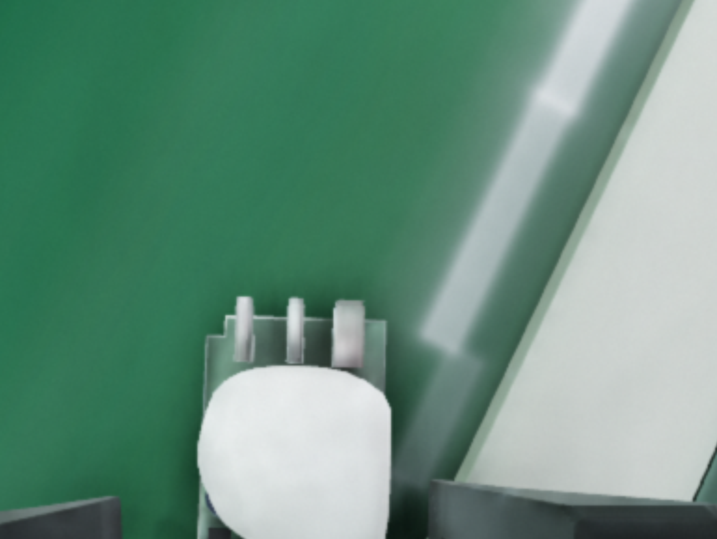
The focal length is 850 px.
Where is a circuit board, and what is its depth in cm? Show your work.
Position in the image: (317, 437)
Edges: (201, 427), (390, 427)
Size in the image = 390 - 201 = 189 px
True size ~ 3.5 cm
Distance from the camera = focal length * true size / size in the image = 850 * 3.5 / 189 = 15.7 cm
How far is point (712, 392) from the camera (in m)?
0.17
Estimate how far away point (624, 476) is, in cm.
16.9
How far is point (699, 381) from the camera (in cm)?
17.1
